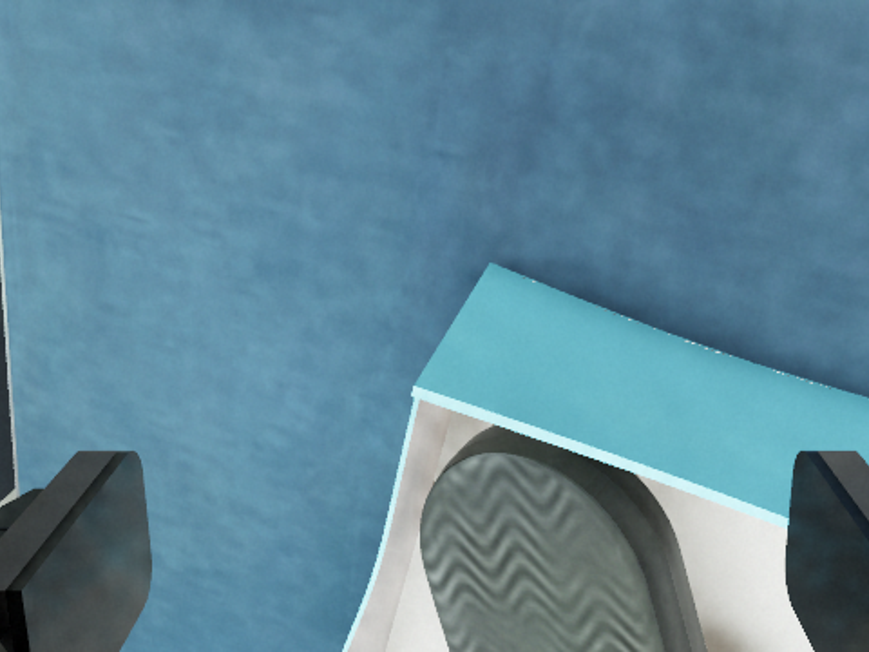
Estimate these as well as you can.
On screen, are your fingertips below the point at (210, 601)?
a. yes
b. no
b
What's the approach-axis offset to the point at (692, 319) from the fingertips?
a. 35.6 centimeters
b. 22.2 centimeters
b
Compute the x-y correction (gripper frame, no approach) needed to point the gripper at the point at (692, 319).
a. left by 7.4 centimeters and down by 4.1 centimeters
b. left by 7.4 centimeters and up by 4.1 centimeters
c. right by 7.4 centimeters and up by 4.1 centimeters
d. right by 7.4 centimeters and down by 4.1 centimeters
d
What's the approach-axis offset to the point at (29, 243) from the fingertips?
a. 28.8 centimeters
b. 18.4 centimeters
a
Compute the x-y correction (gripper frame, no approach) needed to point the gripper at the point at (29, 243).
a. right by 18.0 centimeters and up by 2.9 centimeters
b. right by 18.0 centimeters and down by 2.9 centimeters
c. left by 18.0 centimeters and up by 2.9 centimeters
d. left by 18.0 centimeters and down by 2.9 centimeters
d
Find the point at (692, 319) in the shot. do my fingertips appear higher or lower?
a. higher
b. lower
b
